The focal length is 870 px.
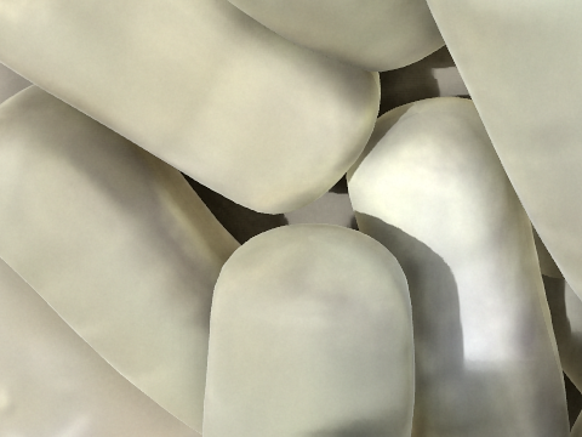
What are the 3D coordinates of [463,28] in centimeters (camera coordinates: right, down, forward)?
(1.7, -1.9, 8.8)

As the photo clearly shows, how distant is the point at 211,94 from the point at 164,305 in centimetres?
3.1

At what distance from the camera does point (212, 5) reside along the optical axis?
0.104 m

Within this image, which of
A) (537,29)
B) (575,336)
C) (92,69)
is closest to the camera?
(537,29)

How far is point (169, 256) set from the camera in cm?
11.9

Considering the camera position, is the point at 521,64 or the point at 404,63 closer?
the point at 521,64

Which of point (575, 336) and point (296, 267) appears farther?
point (575, 336)

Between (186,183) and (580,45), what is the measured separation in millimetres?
61

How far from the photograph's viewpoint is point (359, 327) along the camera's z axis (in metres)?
0.101

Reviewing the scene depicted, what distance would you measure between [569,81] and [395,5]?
0.023 metres

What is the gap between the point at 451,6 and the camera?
87mm

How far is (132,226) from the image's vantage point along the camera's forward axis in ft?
0.385

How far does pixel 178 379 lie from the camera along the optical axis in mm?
126

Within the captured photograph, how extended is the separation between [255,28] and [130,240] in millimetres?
33

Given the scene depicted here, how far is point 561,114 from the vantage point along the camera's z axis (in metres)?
0.090

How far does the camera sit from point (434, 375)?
126mm

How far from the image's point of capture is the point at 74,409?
15.8 centimetres

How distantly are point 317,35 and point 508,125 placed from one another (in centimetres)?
2.5

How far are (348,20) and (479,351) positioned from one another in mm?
52

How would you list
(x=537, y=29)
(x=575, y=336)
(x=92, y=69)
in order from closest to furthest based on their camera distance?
(x=537, y=29), (x=92, y=69), (x=575, y=336)

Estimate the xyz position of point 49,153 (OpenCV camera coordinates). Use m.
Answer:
(-0.031, -0.008, 0.112)

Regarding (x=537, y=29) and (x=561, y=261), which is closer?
(x=537, y=29)

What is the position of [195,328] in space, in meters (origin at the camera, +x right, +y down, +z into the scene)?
(-0.013, 0.015, 0.122)
